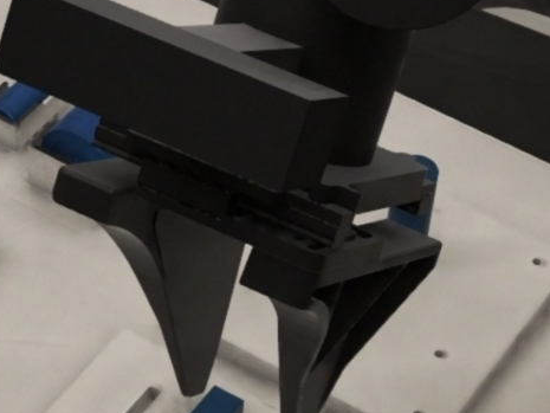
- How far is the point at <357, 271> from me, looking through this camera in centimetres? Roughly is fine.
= 70
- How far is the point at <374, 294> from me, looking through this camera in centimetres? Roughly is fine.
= 75
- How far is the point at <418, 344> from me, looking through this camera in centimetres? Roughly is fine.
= 88
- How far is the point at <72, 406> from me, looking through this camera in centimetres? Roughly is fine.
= 85
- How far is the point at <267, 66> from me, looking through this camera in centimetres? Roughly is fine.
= 64
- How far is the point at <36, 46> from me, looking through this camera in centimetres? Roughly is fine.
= 65
